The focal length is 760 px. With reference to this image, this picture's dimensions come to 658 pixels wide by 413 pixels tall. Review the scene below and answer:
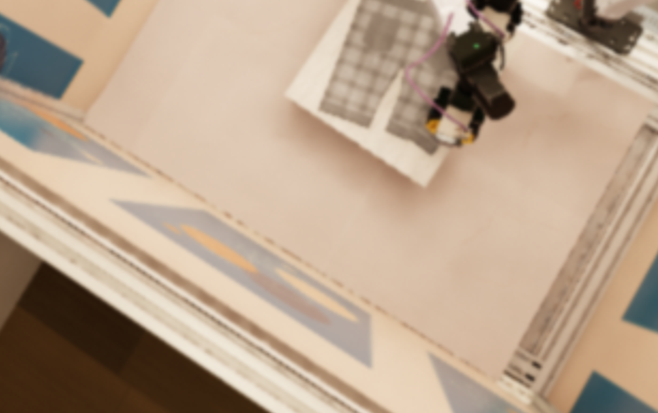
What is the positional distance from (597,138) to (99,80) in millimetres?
1130

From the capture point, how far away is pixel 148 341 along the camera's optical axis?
2545 mm

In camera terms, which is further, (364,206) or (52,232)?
(364,206)

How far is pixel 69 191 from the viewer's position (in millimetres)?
905

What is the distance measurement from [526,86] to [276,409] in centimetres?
128.2

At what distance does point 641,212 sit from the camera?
1.75 metres

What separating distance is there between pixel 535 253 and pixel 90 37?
1079 millimetres

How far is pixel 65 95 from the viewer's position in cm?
166.5

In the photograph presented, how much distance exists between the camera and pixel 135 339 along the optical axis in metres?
2.55

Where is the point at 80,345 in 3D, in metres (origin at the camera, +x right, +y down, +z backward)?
(-0.835, 0.458, -2.559)

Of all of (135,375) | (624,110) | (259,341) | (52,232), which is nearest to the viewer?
(52,232)

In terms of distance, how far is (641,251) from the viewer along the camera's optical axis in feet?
5.45

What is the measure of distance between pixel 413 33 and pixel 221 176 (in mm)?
540

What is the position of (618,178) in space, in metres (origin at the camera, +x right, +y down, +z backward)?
(0.637, -0.067, -1.751)

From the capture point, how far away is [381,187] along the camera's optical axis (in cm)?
173.0

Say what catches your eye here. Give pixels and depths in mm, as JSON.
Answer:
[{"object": "board", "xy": [402, 161], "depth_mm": 1629}]

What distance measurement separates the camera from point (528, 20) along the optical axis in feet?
5.70

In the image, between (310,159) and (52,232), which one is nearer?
(52,232)
